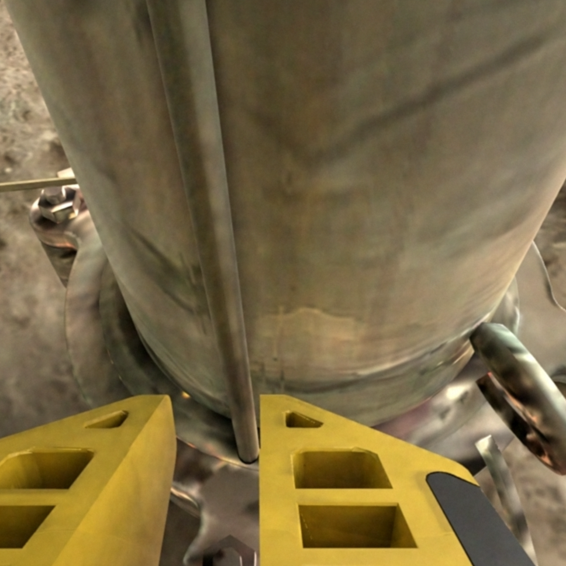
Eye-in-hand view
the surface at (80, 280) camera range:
180 millimeters.
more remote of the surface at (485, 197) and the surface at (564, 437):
The surface at (564, 437).
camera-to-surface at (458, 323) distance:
119 millimeters.
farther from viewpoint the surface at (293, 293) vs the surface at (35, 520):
The surface at (293, 293).
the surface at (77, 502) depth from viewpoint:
63 millimeters.
